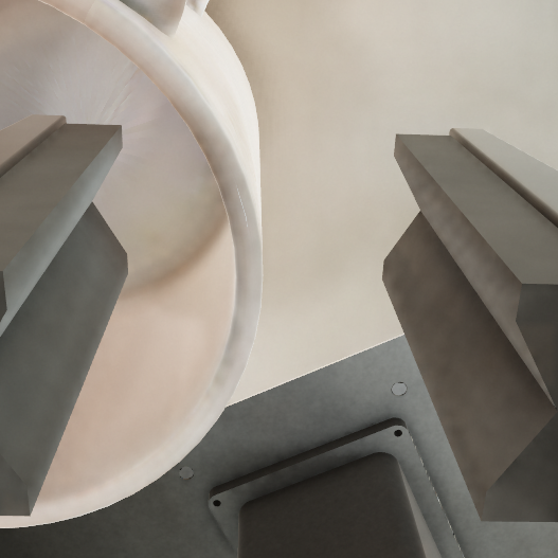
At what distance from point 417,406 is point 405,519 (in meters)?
0.106

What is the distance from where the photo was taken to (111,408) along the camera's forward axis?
0.142m

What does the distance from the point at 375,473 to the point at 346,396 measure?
0.064 metres

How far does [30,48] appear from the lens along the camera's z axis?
0.181 m

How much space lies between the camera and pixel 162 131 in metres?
0.188

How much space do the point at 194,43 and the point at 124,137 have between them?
0.067m

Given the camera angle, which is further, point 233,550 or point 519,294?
point 233,550

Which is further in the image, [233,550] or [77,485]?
[233,550]

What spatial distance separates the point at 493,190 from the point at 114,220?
12.9 cm

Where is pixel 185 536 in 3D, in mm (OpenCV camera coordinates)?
(-80, 220, 671)

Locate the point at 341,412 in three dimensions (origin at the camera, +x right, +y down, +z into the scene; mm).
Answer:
(50, 107, 632)

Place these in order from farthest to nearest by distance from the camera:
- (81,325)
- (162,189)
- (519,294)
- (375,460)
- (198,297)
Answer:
(375,460), (162,189), (198,297), (81,325), (519,294)

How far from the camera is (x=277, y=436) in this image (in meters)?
0.639

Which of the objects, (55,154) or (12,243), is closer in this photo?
(12,243)

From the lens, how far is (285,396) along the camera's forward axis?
0.626m

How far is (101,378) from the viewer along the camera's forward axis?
0.512ft

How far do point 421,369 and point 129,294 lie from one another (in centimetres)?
12.0

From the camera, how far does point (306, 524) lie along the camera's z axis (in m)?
0.588

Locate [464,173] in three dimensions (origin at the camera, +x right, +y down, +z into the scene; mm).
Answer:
(20, -12, 89)

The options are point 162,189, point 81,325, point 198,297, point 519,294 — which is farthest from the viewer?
point 162,189

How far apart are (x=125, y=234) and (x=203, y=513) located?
20.12 inches

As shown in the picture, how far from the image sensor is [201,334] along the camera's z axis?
0.141 m

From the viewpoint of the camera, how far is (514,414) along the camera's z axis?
0.066 metres
